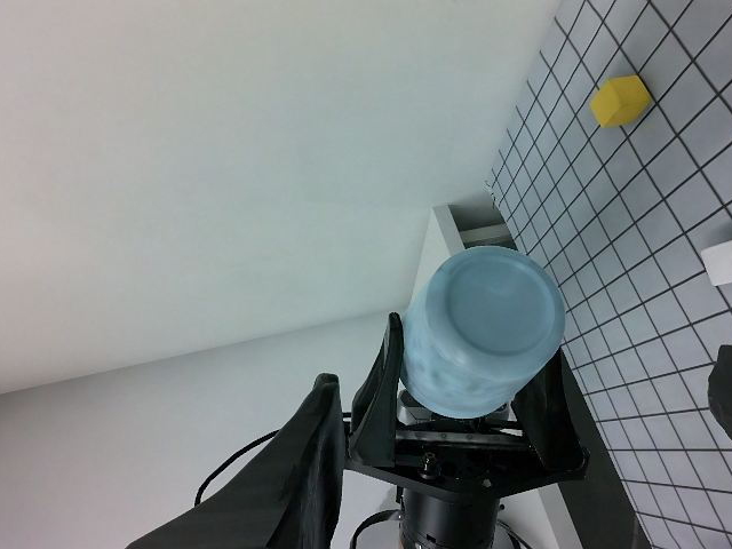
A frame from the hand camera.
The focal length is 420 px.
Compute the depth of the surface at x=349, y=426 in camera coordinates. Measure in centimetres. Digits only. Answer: 24.7
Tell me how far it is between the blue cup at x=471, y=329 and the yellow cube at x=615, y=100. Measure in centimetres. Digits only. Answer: 36.8
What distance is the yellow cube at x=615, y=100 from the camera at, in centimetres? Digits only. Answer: 40.5
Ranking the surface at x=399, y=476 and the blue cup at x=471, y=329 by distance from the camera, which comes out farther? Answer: surface at x=399, y=476
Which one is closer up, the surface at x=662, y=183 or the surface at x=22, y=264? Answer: surface at x=662, y=183
